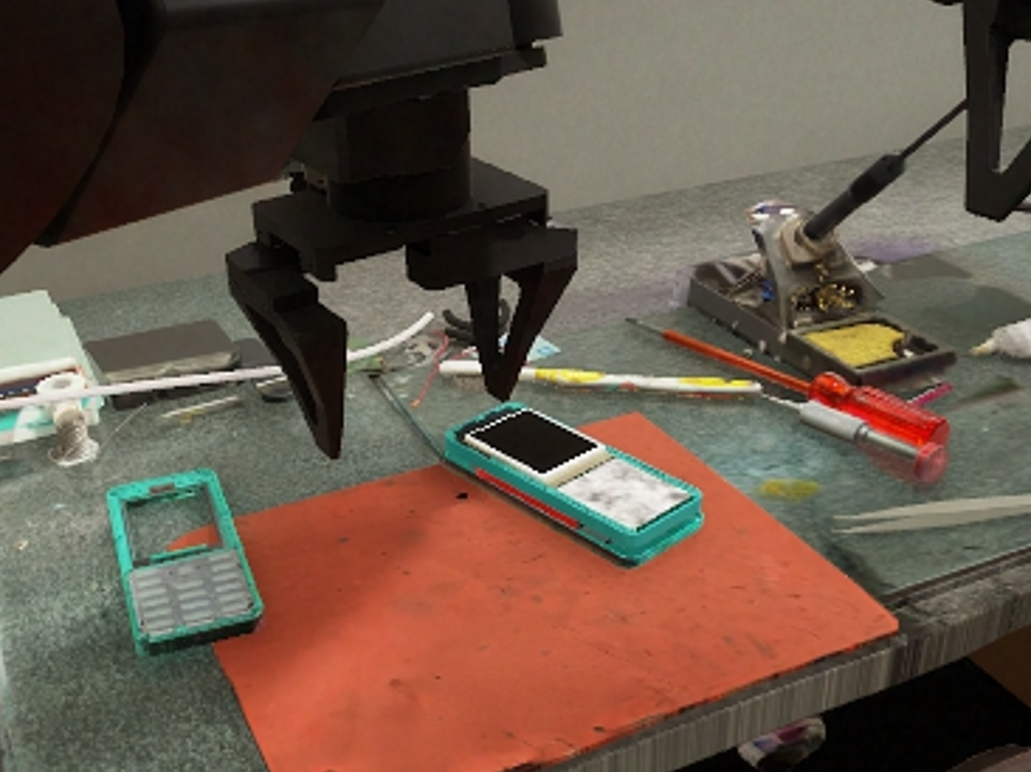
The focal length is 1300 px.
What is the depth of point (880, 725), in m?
0.676
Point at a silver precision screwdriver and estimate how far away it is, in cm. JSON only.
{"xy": [860, 435], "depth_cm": 62.9}
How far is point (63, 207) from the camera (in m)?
0.255
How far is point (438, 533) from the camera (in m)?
0.577
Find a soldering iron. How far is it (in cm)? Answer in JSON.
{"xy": [835, 209], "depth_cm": 67.9}
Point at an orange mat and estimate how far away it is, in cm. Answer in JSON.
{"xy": [387, 635], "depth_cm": 51.5}
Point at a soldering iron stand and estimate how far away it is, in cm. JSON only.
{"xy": [809, 288], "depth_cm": 71.7}
